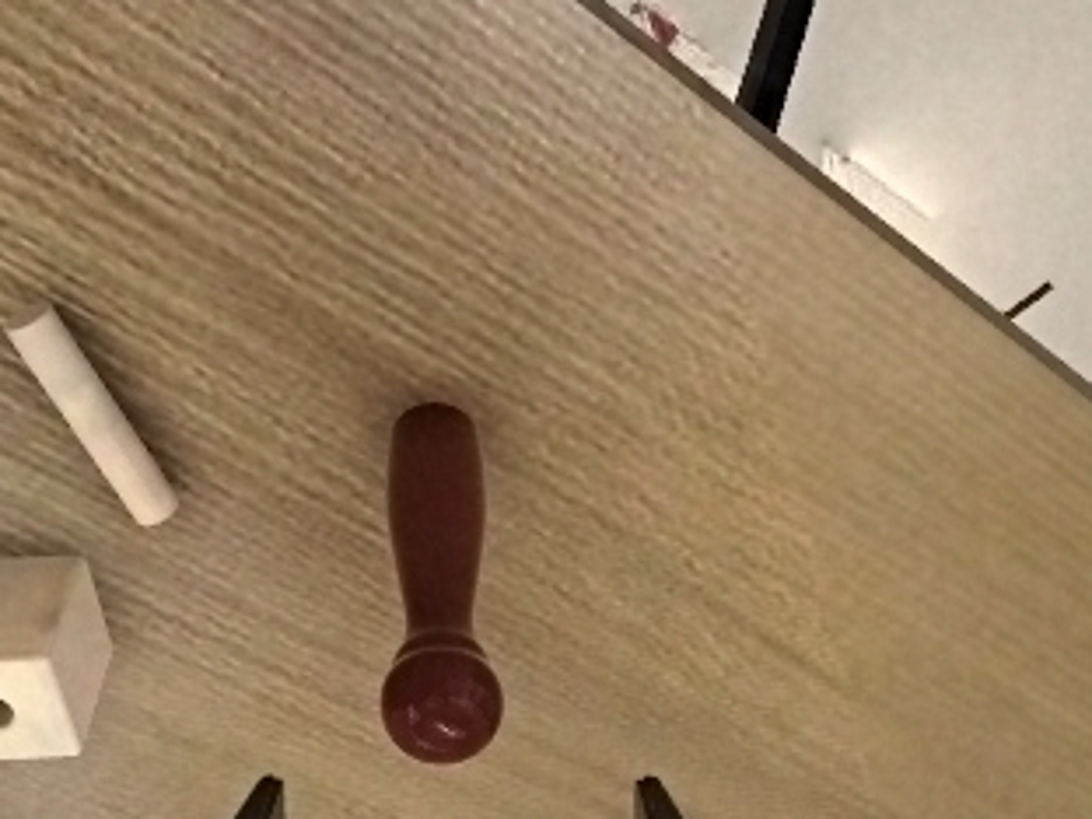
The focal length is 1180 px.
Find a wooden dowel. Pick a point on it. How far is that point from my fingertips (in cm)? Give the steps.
Where the fingertips would meet: pixel (459, 818), depth ≈ 15.0 cm
Wooden dowel: pixel (117, 435), depth ≈ 21.7 cm
Forward = object depth - fingertip depth = 21.7 - 15.0 = 6.7 cm
Right of the fingertips ≈ -6.4 cm
Down from the fingertips ≈ -4.4 cm
Total distance = sqrt(forward^2 + right^2 + down^2) = sqrt(6.7^2 + (-6.4)^2 + (-4.4)^2) = 10.3 cm
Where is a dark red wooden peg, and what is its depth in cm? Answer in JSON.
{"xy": [425, 701], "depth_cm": 16.7}
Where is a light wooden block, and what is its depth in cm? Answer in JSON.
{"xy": [36, 649], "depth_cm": 22.1}
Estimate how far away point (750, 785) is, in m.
0.29
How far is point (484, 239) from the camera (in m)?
0.20
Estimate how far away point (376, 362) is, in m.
0.22
